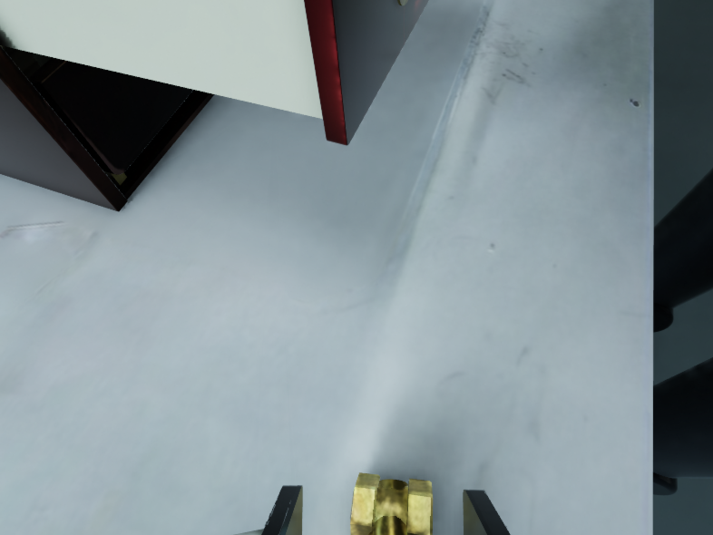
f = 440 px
**Estimate the camera's range to the brass valve at (405, 522).
1: 9.7 cm 2: 19.3 cm**
2

**What's the camera's distance to the point at (209, 222)?
1: 53.3 cm 2: 30.7 cm 3: 10.2 cm 4: 17.6 cm**
2

**please estimate depth for the point at (357, 228)
1: 14.2 cm 2: 29.6 cm**
2

**what is distance of the point at (192, 397) to the camera
1: 24.8 cm 2: 79.0 cm 3: 44.3 cm 4: 140.8 cm**
1

**How far is the point at (611, 42) from me, looking through this camera?
1: 37.7 cm 2: 66.6 cm 3: 117.5 cm**
1

